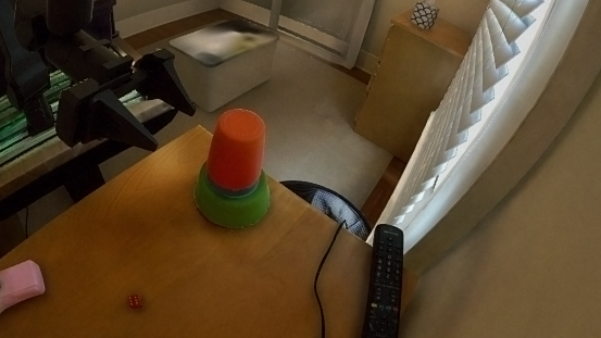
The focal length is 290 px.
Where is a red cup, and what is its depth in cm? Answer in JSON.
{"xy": [245, 133], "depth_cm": 33.0}
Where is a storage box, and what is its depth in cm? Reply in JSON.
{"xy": [258, 61], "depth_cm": 185.8}
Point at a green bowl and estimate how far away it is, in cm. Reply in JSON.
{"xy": [224, 210], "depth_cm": 38.6}
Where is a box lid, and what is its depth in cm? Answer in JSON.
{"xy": [200, 49], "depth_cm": 160.3}
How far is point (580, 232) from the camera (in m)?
0.125
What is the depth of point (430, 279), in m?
0.381
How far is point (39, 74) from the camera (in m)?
0.388
